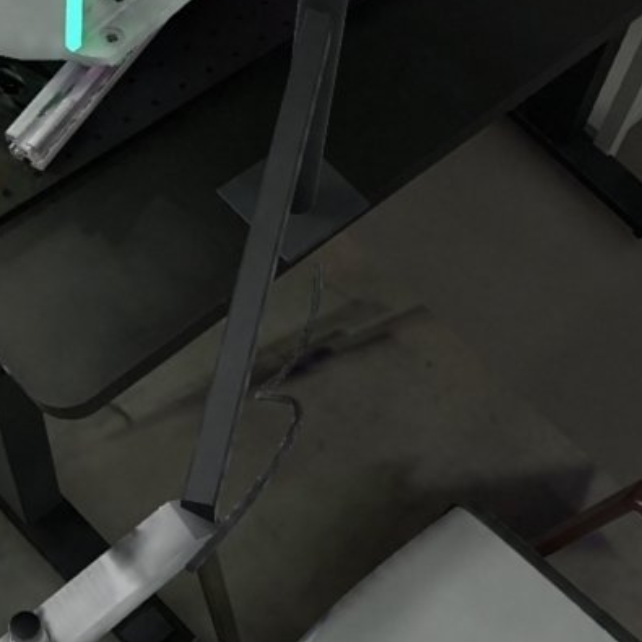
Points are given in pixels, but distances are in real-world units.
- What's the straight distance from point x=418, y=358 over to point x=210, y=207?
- Approximately 0.96 m.
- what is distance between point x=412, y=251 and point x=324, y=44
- Approximately 1.21 m.
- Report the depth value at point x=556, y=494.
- Approximately 1.76 m.
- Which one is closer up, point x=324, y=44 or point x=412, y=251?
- Point x=324, y=44.
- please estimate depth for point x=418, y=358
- Approximately 1.84 m.
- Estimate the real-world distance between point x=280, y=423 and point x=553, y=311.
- Approximately 0.45 m.
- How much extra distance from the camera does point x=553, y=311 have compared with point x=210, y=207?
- Approximately 0.98 m.
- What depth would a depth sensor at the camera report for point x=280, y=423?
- Approximately 1.77 m.
